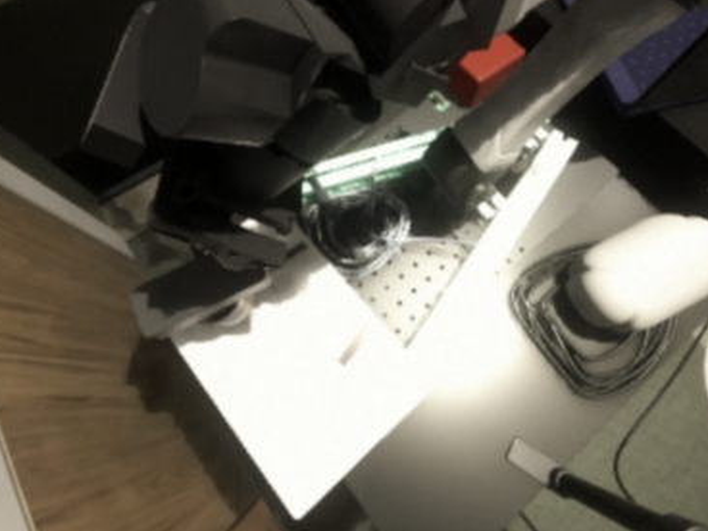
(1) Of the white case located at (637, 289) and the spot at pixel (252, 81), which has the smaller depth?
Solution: spot at pixel (252, 81)
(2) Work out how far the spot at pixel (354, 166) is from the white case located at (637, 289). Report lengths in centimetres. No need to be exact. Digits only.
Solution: 37
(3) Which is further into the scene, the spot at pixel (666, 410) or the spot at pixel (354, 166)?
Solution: spot at pixel (666, 410)
